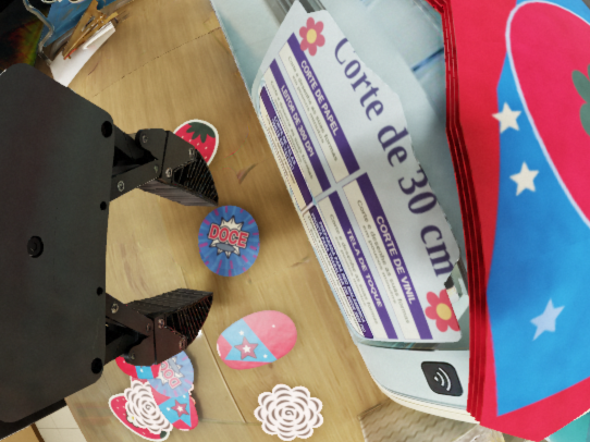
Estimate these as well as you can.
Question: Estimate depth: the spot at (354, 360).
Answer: 20.9 centimetres.

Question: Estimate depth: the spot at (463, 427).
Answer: 11.9 centimetres.

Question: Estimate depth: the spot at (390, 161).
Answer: 10.4 centimetres.

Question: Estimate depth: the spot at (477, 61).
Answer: 5.7 centimetres.

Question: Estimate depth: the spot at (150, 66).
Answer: 26.1 centimetres.

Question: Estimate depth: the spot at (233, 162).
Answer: 23.7 centimetres.

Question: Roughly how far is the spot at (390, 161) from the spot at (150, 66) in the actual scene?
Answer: 28.9 centimetres.

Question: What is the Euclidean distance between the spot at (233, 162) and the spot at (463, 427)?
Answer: 25.5 centimetres.

